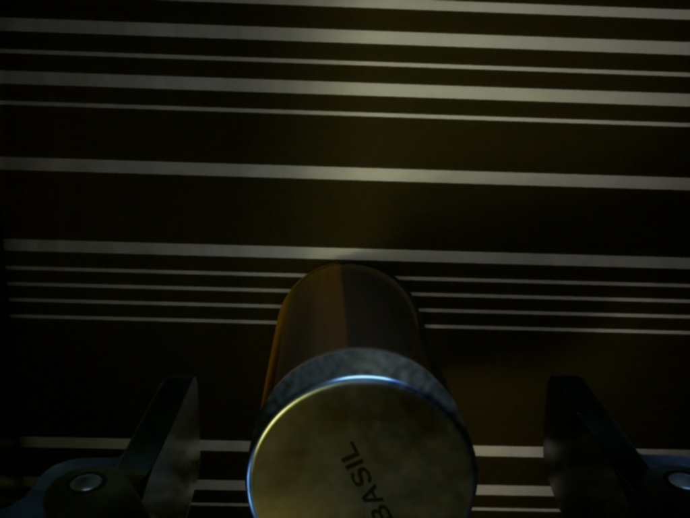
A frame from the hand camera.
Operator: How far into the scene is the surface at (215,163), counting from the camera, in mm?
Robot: Its depth is about 219 mm.
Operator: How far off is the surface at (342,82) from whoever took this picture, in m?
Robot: It's 0.214 m away.
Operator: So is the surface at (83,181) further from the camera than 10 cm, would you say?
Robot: yes
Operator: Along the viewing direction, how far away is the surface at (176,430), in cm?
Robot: The camera is 13.3 cm from the surface at (176,430).
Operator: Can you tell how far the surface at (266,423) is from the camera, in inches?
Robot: 5.5 in, roughly.
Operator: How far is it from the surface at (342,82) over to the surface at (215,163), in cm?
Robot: Looks like 4.3 cm.
